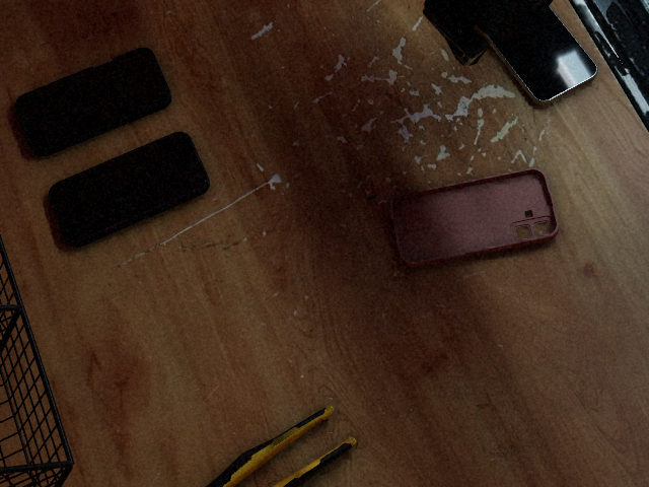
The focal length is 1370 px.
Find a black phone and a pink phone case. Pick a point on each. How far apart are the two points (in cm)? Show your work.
Black phone: pixel (135, 86), depth ≈ 138.1 cm
Pink phone case: pixel (425, 215), depth ≈ 129.5 cm
Difference across the image ≈ 31.4 cm
Depth difference = 138.1 - 129.5 = 8.6 cm
Distance = sqrt(difference across the image^2 + depth difference^2) = sqrt(31.4^2 + 8.6^2) = 32.6 cm
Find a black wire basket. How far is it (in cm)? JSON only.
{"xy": [19, 310], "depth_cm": 94.1}
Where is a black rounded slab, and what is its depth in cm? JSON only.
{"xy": [63, 145], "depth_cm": 136.0}
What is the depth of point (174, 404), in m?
1.243
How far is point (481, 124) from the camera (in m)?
1.333
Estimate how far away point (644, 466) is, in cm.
117.3
